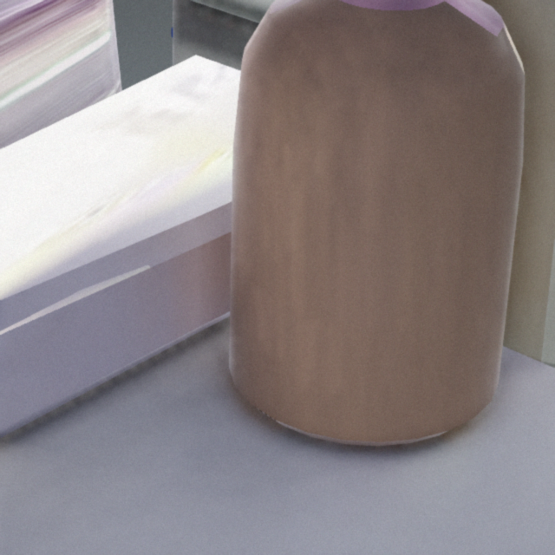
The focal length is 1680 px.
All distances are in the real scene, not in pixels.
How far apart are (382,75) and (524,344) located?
5.12 inches

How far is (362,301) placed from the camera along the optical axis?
44.4 centimetres

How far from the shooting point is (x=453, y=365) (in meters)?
0.460

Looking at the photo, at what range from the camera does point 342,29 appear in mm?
428

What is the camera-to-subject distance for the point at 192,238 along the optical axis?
1.637 ft

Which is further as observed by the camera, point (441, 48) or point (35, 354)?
point (35, 354)

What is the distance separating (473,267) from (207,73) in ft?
0.622

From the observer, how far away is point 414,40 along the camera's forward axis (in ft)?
1.393

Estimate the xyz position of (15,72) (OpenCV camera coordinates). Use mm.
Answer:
(-96, -75, 615)

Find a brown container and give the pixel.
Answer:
[343,310]

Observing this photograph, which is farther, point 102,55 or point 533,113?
point 102,55

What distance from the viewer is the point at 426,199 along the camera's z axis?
0.431 m

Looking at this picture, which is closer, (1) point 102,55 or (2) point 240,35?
(1) point 102,55

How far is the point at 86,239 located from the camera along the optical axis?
48.5 centimetres

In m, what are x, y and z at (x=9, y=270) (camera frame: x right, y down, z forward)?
(-0.074, -0.002, 0.466)

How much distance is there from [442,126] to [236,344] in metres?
0.097

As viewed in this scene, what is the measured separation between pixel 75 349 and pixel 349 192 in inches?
3.77

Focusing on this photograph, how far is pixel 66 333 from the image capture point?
1.533ft
